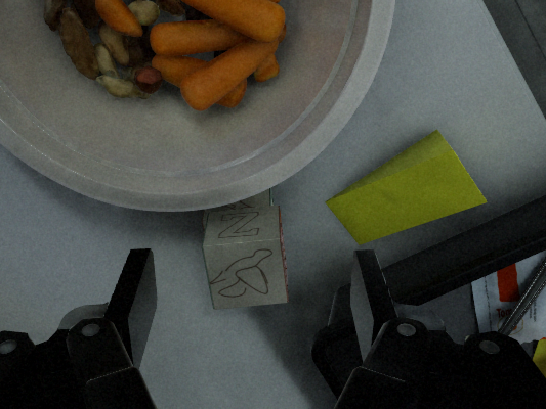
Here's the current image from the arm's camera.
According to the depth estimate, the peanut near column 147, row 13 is 23 cm from the camera.
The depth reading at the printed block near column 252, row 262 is 23 cm.
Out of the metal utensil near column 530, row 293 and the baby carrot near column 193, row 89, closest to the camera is the baby carrot.
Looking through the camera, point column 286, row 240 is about 29 cm away.
